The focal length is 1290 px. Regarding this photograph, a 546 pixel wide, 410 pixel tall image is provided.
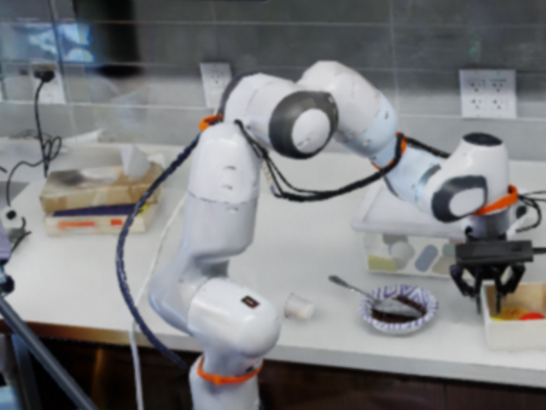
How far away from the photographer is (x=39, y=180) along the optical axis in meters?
3.22

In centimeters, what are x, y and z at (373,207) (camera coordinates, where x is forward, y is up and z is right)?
(267.4, -0.4, 20.7)

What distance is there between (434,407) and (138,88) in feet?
3.52

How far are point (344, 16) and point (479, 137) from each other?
63.4 cm

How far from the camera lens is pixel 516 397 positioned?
237.3 centimetres

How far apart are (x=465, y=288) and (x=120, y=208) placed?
3.009 feet

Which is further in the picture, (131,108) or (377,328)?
(131,108)

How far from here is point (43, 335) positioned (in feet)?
8.68

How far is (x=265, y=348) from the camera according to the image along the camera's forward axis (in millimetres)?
1977

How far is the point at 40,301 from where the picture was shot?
270.5cm

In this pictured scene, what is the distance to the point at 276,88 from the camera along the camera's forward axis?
6.437 ft

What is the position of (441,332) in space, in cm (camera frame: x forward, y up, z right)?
(244.8, -24.1, 31.9)

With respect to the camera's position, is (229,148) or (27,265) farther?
(27,265)

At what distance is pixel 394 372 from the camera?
241.3cm

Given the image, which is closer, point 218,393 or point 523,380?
point 218,393

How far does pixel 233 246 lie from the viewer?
77.77 inches

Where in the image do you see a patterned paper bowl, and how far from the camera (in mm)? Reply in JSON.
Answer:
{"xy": [397, 293], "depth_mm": 2540}

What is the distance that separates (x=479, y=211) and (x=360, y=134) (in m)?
0.33
